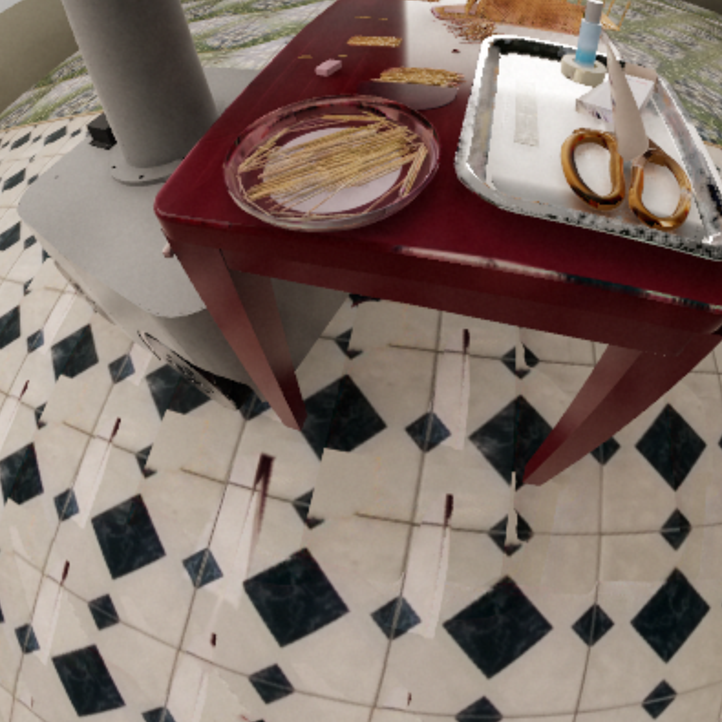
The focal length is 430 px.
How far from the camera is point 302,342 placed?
0.67 metres

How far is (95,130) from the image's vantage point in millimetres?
609

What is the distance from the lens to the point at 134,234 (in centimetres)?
50.0

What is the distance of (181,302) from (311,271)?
226 mm

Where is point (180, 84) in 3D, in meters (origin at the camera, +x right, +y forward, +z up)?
(-0.261, 0.473, 0.381)

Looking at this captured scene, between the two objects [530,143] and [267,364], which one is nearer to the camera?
[530,143]

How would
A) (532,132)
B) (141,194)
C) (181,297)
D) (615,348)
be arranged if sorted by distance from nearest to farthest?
(532,132) < (615,348) < (181,297) < (141,194)

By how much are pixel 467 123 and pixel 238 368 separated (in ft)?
1.38

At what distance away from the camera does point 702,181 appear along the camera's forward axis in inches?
9.17

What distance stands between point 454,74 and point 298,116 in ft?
0.53

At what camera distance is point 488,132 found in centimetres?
27.6

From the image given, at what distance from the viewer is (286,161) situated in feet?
0.90

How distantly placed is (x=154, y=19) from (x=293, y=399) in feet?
1.86

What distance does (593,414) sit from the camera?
35.8cm

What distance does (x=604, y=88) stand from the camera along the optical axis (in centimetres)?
28.5

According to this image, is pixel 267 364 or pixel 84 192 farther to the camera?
pixel 84 192

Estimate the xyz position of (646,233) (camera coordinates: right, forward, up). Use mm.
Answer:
(169, 204, 67)
